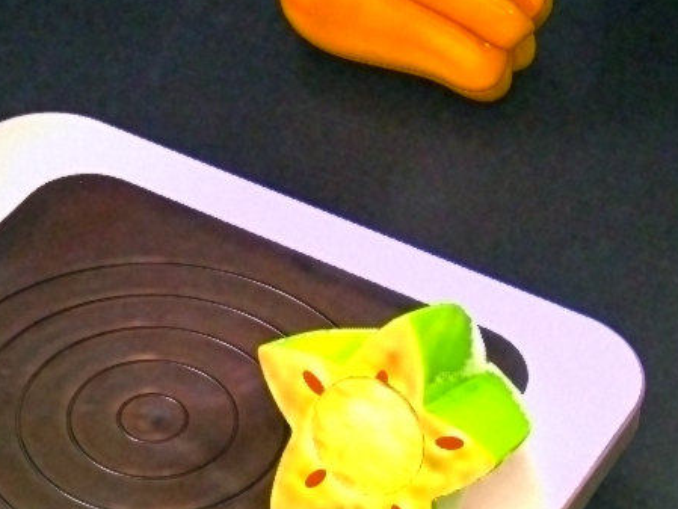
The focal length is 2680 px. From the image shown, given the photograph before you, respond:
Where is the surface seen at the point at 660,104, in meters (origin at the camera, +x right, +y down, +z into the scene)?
(0.077, -0.036, 0.644)

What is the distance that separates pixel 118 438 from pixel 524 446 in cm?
7.6

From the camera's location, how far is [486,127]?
0.633 meters

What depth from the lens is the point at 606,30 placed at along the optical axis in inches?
26.19

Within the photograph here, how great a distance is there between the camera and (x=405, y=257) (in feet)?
1.785

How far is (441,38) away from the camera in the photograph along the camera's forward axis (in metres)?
0.622

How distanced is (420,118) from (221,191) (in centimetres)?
9.1

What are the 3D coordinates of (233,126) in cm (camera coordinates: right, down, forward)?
(-2.5, -3.0, 62.9)

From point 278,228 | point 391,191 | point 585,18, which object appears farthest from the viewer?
point 585,18

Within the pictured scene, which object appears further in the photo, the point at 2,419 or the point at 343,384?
the point at 2,419

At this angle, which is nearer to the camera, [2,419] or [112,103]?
[2,419]

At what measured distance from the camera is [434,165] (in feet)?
2.039

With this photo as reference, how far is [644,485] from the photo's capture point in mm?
546

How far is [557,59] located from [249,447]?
0.190 metres

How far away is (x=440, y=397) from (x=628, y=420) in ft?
0.191

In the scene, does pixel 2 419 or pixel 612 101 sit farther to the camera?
pixel 612 101

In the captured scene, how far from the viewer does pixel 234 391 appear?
1.677 ft

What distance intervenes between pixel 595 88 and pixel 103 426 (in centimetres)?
19.4

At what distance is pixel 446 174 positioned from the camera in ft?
2.032

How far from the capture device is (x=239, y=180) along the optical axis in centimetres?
56.0

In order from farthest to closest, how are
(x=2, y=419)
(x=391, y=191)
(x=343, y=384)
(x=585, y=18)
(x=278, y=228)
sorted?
1. (x=585, y=18)
2. (x=391, y=191)
3. (x=278, y=228)
4. (x=2, y=419)
5. (x=343, y=384)

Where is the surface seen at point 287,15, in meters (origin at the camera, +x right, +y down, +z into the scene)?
(-0.012, -0.056, 0.634)

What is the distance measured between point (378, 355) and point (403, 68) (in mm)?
181
